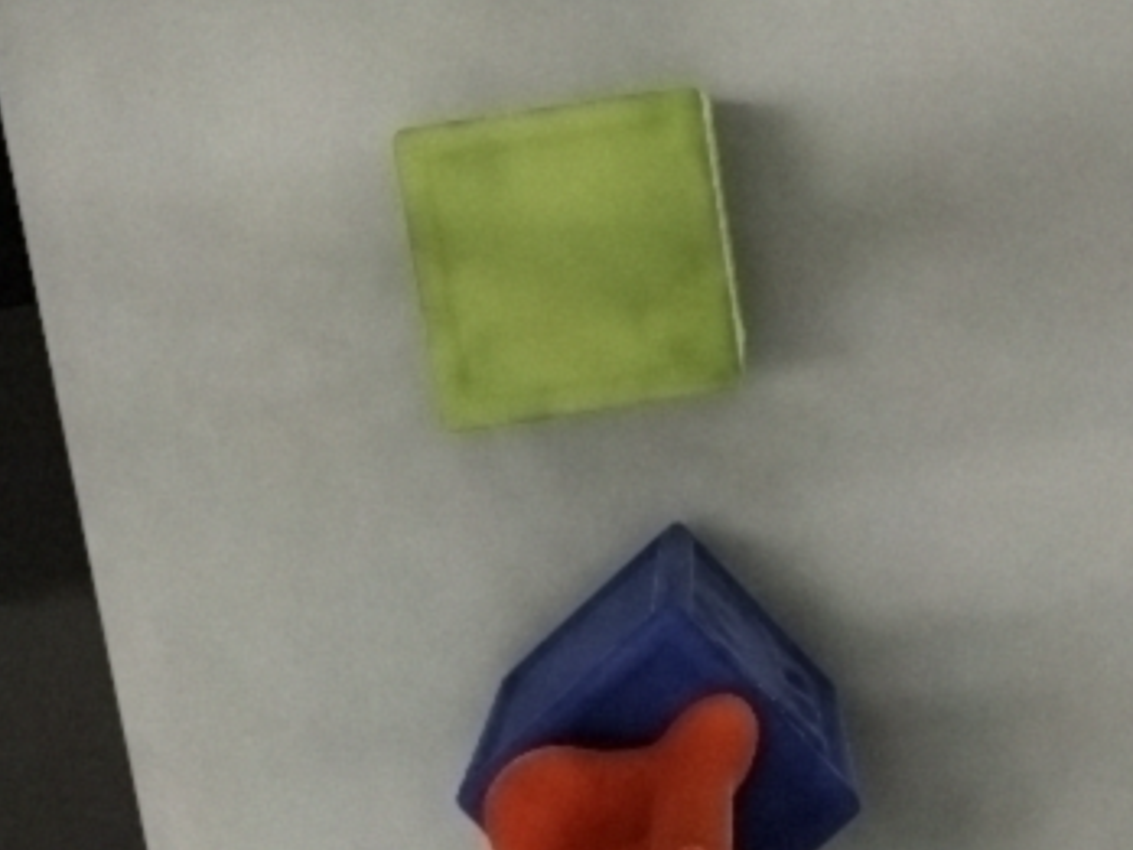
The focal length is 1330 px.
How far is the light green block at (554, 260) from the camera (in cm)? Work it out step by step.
Real size ≈ 5.5 cm
Endpoints: (416, 282), (728, 234)
Size in the image = √((728 − 416)² + (282 − 234)²) = 316 px
Distance = focal length × real size ÷ size in the image = 1330 × 5.5 ÷ 316 = 23.1 cm
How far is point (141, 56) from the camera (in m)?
0.284
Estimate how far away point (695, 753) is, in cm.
22.7
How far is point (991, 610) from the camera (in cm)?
29.5
